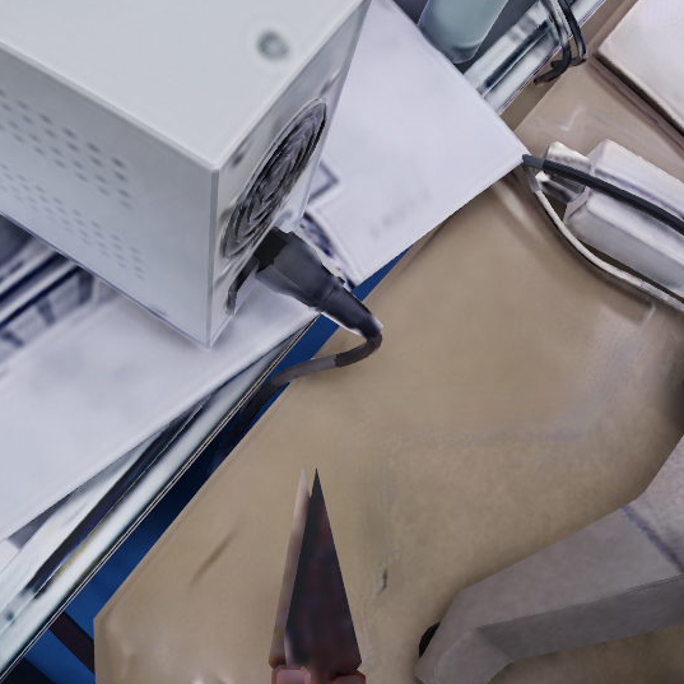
Where along the depth axis is the red snips at <313, 618>, counting from the camera?
Answer: 10.5 cm
Please verify whether the lens is less than 48 cm from the black power cord plug at <305, 280>. True or false?
Answer: True
Depth estimate for the white power supply box at <196, 97>, please.
Answer: 16.8 cm
How far does the camera sit from pixel <363, 114>?
Answer: 36.1 cm
Quick one: pixel <73, 419> or pixel <152, 128>, which is farther out from the camera?
Answer: Pixel <73, 419>
